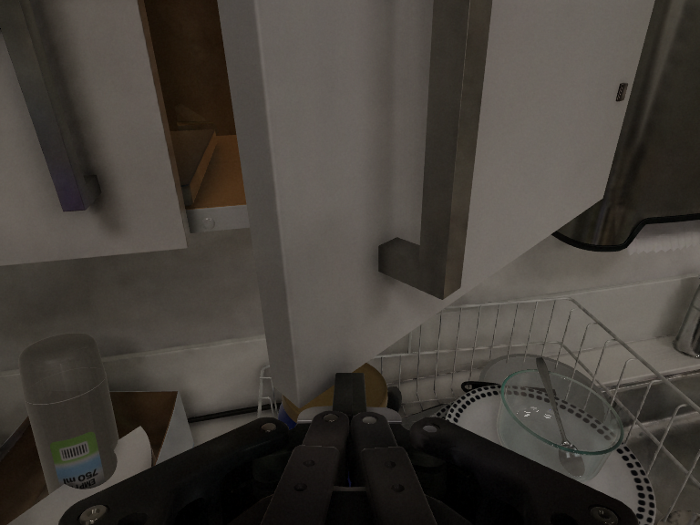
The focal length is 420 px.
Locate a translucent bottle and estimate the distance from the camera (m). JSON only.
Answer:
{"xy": [64, 397], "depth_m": 0.519}

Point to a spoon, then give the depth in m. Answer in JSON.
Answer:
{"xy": [566, 442], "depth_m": 0.576}

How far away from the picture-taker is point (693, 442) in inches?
34.12

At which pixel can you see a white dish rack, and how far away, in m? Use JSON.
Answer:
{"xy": [488, 377], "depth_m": 0.781}

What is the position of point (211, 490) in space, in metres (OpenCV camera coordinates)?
(-0.036, 0.059, 0.110)

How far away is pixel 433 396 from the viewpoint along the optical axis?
80.4cm

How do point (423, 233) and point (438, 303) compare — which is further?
point (438, 303)

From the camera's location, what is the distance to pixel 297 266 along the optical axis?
5.63 inches

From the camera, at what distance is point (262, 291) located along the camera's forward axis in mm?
156

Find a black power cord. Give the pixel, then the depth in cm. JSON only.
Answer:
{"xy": [250, 409], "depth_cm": 76.9}

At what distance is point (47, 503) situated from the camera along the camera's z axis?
515 millimetres

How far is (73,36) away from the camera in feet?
0.758

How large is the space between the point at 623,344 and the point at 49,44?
2.441 ft

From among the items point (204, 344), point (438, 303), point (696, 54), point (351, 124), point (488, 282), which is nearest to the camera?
point (351, 124)

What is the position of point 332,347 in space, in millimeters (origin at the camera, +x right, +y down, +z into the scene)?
(-7, 34, 171)

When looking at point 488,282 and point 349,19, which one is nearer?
point 349,19

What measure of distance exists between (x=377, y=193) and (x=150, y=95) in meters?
0.174

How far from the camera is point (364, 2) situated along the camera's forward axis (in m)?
0.127

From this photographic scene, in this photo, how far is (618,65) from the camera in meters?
0.296

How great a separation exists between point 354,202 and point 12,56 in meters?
0.188

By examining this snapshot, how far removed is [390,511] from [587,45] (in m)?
0.275
